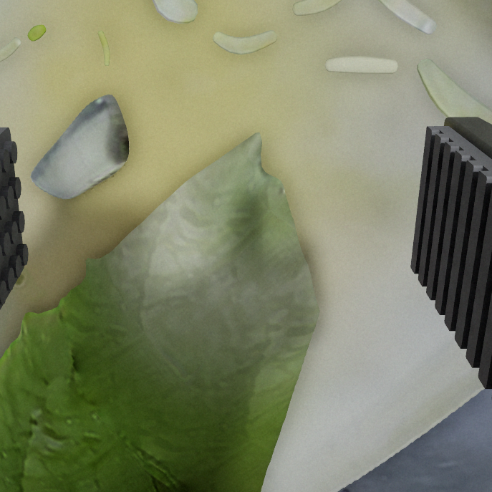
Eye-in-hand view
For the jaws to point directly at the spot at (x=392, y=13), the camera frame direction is up.
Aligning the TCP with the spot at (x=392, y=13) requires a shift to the right.
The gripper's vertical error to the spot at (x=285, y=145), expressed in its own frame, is 38 millimeters down.
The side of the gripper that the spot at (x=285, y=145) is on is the right.
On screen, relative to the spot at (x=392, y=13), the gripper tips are lower.
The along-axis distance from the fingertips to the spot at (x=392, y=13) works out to 168 millimeters.
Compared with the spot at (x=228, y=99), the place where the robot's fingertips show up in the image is lower.
